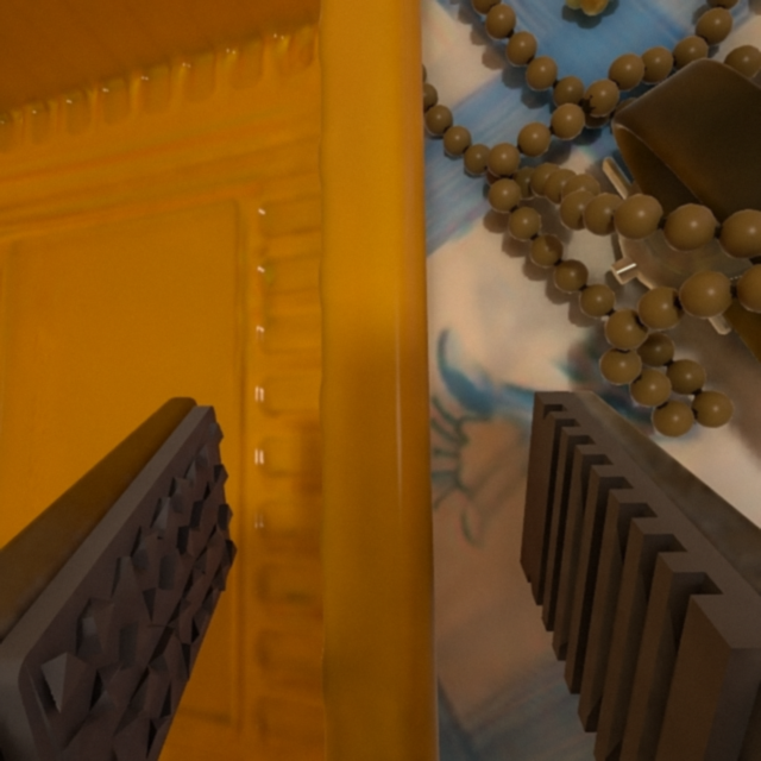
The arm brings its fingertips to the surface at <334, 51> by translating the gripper 6 mm left, 50 mm up and 14 mm forward.
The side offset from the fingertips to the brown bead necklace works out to 54 mm right.
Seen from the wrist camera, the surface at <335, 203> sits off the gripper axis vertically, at 33 mm up.
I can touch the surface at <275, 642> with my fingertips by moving 25 mm left, 66 mm down and 41 mm forward.
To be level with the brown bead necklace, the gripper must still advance 23 mm.
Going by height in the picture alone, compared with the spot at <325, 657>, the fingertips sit higher.
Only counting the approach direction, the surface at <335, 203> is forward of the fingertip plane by 6 mm.
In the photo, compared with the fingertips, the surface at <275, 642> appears lower.
